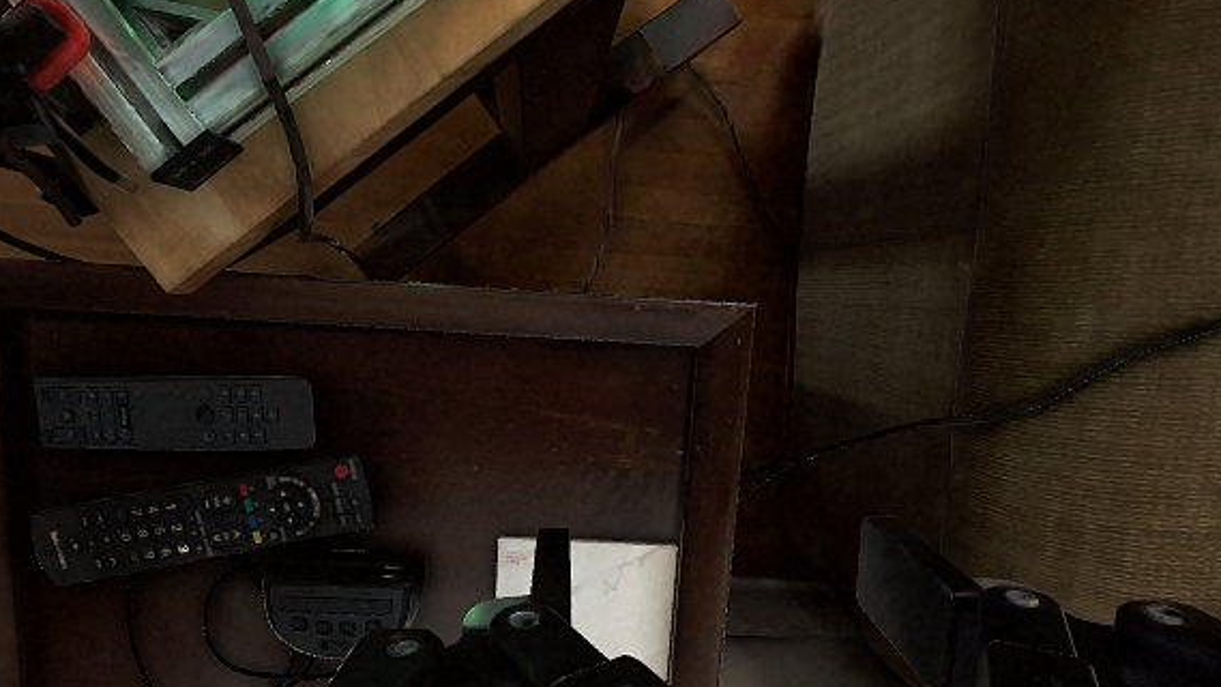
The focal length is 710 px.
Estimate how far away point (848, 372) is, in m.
0.883
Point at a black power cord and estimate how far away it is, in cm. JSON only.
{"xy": [1082, 378], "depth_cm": 45.9}
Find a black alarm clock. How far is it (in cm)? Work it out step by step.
Location: (316, 612)
Opposite edges: (263, 604), (420, 604)
Size in pixels = 420 − 263 = 157 px
Physical size ≈ 9.6 cm
Depth = focal length × physical size ÷ size in pixels = 710 × 9.6 ÷ 157 = 43.4 cm
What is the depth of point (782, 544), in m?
1.206
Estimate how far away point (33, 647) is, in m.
0.483
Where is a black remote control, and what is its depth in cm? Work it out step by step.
Location: (86, 542)
Opposite edges: (34, 551), (373, 488)
Size in pixels = √((373 − 34)² + (551 − 488)²) = 345 px
Physical size ≈ 21.6 cm
Depth = focal length × physical size ÷ size in pixels = 710 × 21.6 ÷ 345 = 44.5 cm
